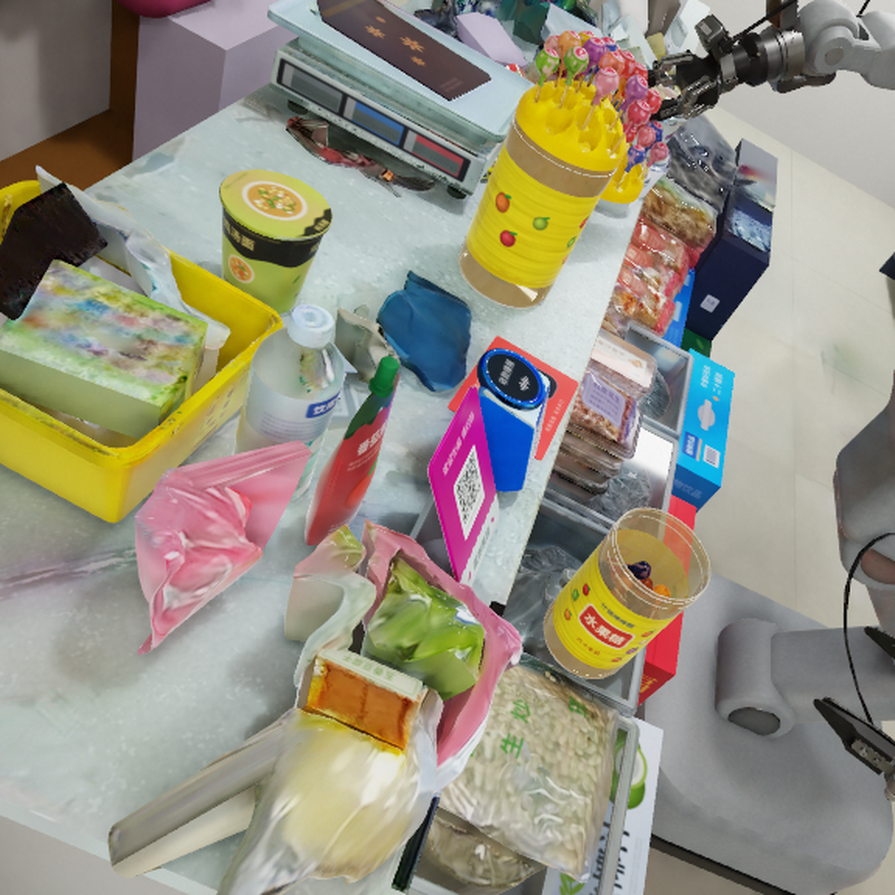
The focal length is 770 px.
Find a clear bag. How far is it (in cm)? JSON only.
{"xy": [282, 797], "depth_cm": 46.1}
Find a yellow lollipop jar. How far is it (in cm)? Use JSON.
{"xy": [515, 249], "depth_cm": 94.1}
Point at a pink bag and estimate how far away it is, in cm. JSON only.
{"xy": [205, 511], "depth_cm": 55.1}
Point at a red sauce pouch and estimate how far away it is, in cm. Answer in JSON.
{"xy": [362, 456], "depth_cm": 60.2}
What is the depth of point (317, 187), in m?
1.006
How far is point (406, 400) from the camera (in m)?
0.825
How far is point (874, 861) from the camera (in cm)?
147.3
